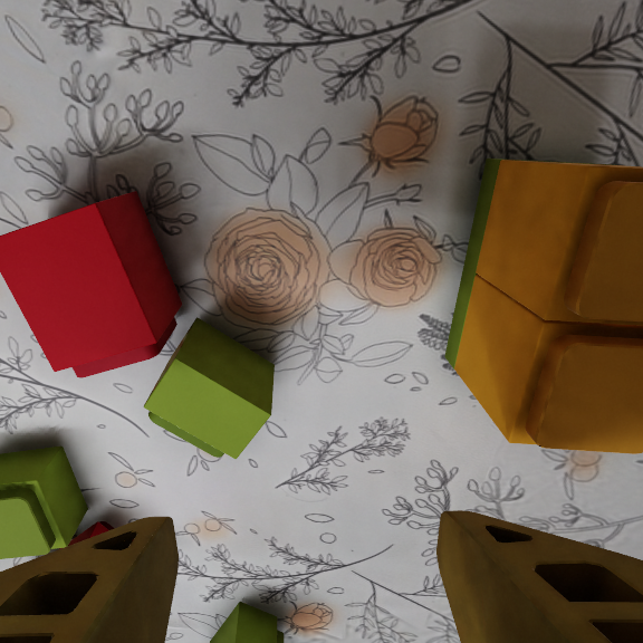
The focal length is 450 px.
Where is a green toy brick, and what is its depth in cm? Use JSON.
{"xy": [39, 508], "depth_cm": 15.9}
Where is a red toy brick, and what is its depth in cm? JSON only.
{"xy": [98, 298], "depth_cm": 11.7}
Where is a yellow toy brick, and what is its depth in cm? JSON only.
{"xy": [557, 221], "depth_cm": 9.4}
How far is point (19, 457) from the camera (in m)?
0.171
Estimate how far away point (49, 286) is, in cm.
11.6
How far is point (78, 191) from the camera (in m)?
0.139
